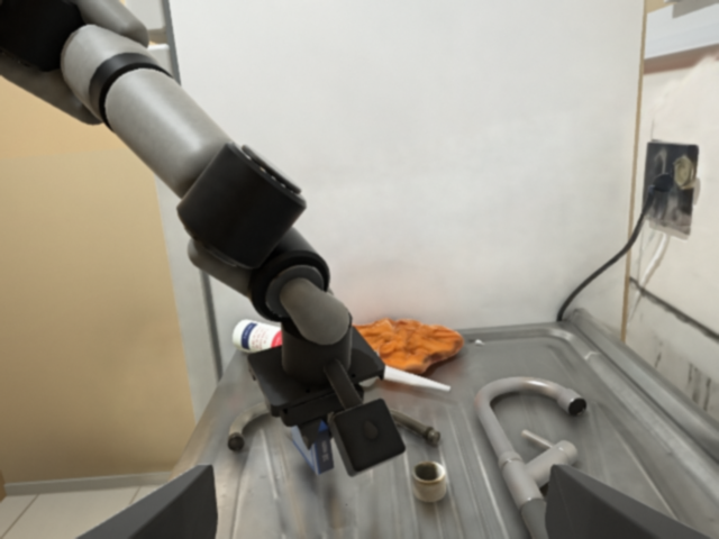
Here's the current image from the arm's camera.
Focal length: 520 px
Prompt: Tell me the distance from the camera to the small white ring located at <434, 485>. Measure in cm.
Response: 44.4

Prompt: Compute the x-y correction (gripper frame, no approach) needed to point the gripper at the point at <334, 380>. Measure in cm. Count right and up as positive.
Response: -2.3, -12.0

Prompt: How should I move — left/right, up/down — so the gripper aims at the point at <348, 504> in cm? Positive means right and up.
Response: -1.4, -25.8

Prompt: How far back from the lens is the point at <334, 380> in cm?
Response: 38.9

